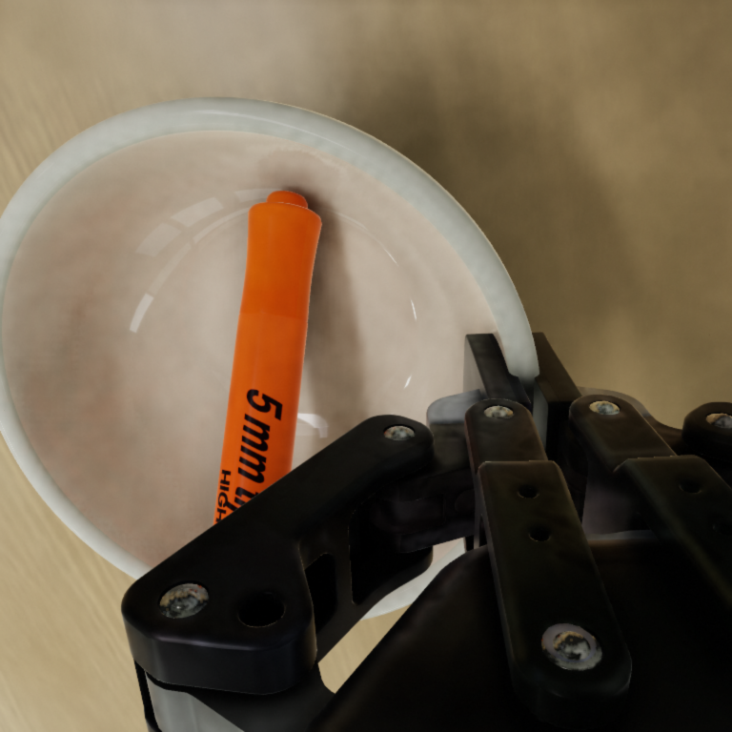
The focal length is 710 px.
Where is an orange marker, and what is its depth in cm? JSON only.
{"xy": [262, 447], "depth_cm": 17.2}
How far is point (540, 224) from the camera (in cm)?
22.3
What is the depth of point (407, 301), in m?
0.198
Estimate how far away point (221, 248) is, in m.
0.202
